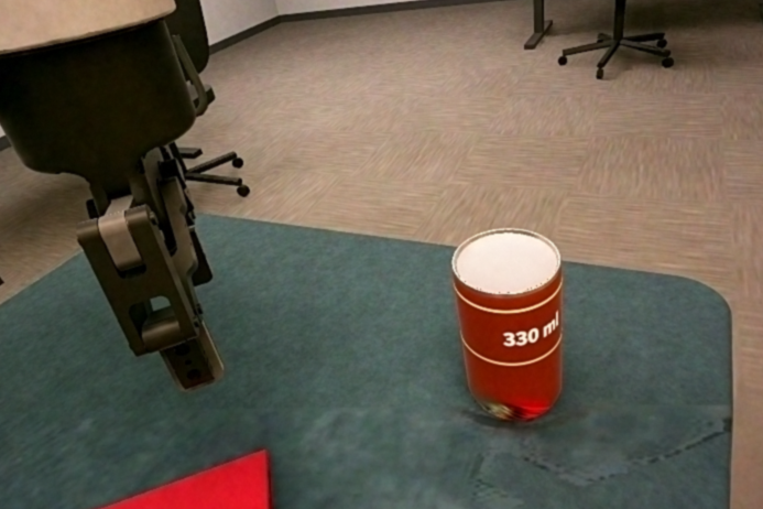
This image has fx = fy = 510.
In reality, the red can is 62 millimetres wide.
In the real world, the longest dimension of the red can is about 127 millimetres.
